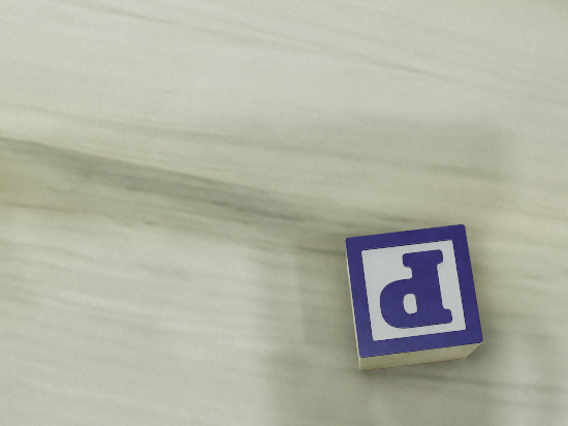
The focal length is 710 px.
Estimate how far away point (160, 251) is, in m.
0.200
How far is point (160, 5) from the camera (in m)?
0.215
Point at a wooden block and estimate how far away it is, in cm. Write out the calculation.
Location: (412, 275)
Opposite edges: (352, 304), (474, 289)
Apparent span = √((474 − 352)² + (304 − 289)²) = 123 px
Real span ≈ 2.9 cm
Depth = focal length × real span ÷ apparent span = 710 × 2.9 ÷ 123 = 16.7 cm
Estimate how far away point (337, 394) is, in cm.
19.3
